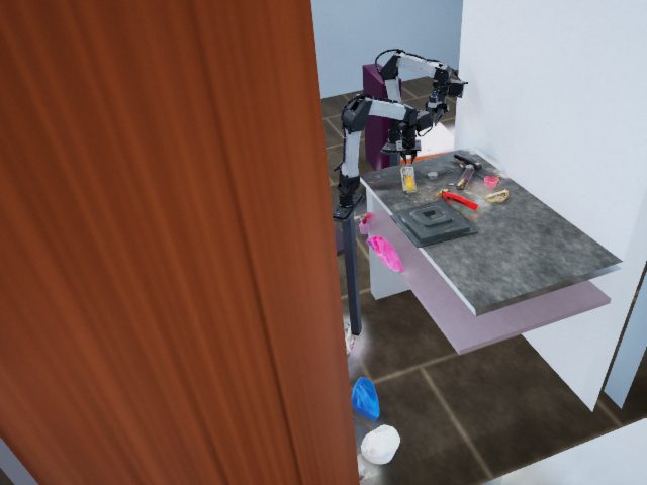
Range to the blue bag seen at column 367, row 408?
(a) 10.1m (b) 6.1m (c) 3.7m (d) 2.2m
d
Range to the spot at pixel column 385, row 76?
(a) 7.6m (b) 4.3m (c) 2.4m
c
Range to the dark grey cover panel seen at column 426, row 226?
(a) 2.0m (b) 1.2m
a
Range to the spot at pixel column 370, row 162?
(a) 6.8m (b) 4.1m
b
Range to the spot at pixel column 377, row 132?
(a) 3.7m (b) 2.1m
a
